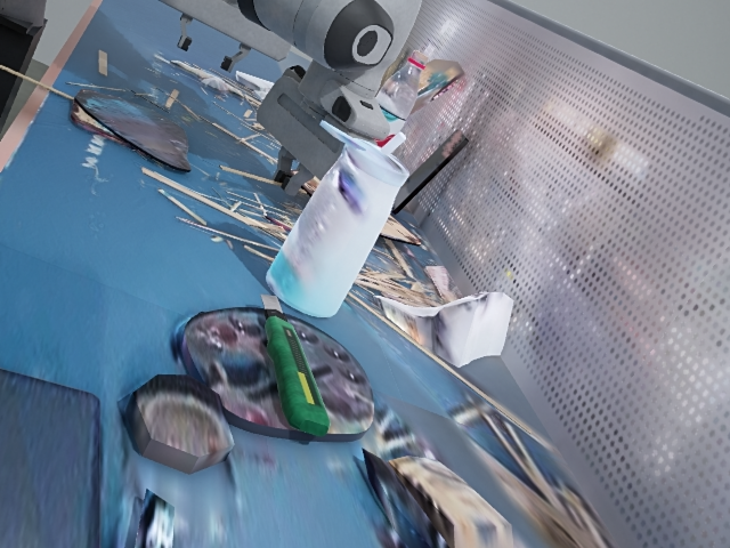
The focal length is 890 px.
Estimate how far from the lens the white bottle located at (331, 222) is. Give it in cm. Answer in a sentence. Measured from the camera, the white bottle located at (331, 222) is 82.7 cm away.
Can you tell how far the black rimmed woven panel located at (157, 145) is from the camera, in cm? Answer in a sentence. Measured from the camera, the black rimmed woven panel located at (157, 145) is 105.7 cm away.
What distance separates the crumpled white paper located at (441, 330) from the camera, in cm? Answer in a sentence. In this image, the depth of the crumpled white paper located at (441, 330) is roughly 94.9 cm.
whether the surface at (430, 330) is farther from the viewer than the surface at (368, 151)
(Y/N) Y.
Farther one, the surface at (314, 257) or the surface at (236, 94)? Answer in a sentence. Comparing the surface at (236, 94) and the surface at (314, 257), the more distant object is the surface at (236, 94).
